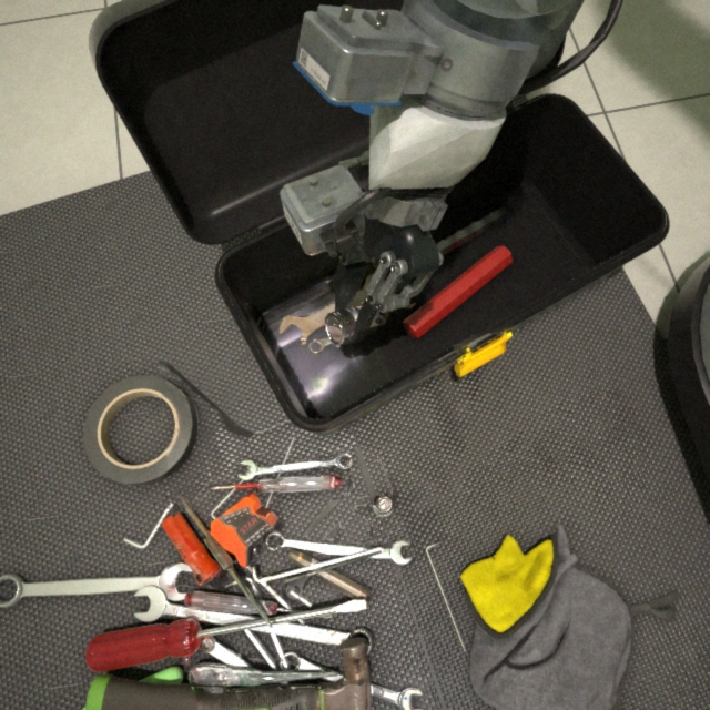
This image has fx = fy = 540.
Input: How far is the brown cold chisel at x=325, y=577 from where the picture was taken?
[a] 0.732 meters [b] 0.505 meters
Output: b
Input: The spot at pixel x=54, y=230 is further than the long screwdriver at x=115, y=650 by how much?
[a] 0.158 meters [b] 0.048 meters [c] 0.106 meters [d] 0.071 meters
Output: a
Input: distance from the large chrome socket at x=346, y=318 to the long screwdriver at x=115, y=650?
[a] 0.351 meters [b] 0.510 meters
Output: a
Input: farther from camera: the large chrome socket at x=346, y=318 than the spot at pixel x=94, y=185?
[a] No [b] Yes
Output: a
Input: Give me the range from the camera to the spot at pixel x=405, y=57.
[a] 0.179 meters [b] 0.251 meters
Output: b
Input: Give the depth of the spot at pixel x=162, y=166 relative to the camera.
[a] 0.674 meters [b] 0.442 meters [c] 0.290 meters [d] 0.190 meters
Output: b
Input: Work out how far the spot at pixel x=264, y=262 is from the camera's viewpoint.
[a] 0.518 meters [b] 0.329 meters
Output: a
